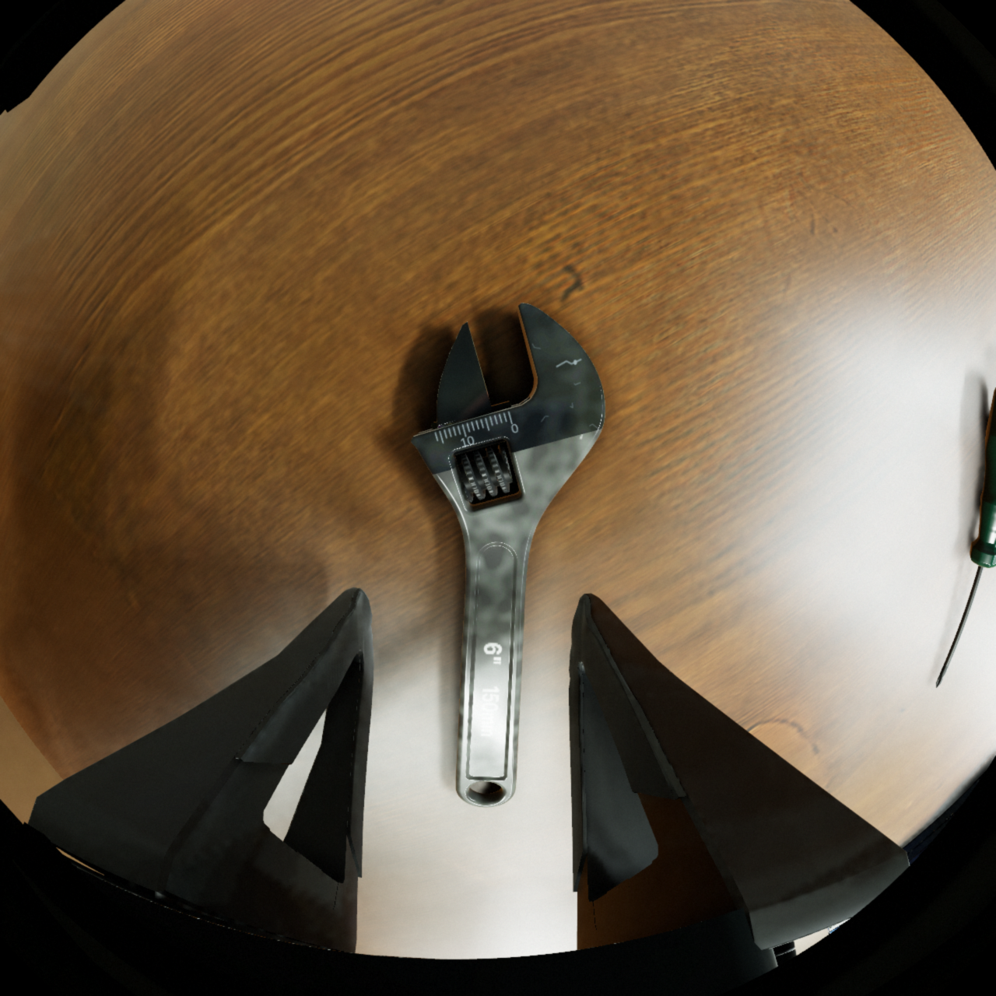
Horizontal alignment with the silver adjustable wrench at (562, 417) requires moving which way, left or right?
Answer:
Right
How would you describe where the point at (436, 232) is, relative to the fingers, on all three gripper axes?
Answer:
0.9 cm left, 7.9 cm up, 4.2 cm forward
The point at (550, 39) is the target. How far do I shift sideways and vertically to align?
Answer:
2.0 cm right, 14.3 cm up
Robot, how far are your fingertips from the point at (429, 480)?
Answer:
3.4 cm
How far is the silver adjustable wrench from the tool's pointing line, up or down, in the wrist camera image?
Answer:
4.0 cm up
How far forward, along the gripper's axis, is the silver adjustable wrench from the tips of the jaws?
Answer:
1.8 cm
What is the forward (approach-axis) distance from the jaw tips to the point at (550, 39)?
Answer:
6.2 cm
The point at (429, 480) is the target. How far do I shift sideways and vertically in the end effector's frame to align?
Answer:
1.1 cm left, 2.1 cm up
